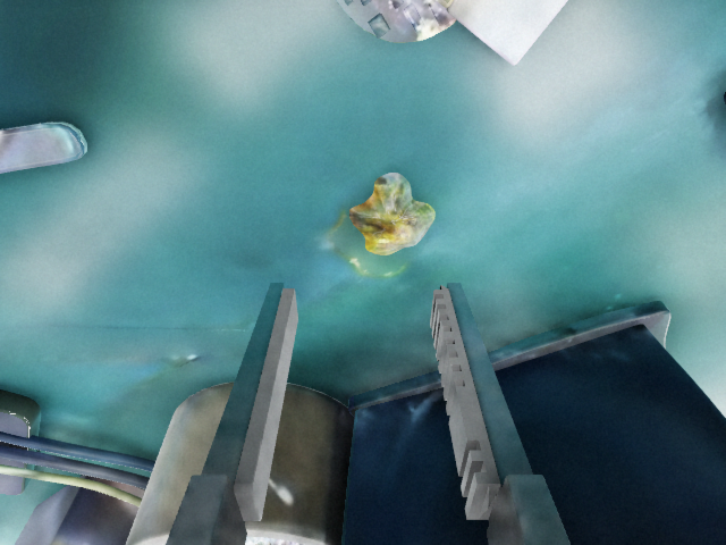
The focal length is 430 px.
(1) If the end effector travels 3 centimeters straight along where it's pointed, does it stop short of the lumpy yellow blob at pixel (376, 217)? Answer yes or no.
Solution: no
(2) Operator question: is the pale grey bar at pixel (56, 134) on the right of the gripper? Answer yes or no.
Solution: no
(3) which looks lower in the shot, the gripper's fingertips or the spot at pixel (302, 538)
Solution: The spot at pixel (302, 538).
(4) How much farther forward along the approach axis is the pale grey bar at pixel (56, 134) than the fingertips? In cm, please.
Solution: 1.4 centimeters.
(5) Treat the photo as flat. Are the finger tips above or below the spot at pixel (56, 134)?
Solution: Below.
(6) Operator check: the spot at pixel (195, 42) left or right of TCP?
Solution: Left.
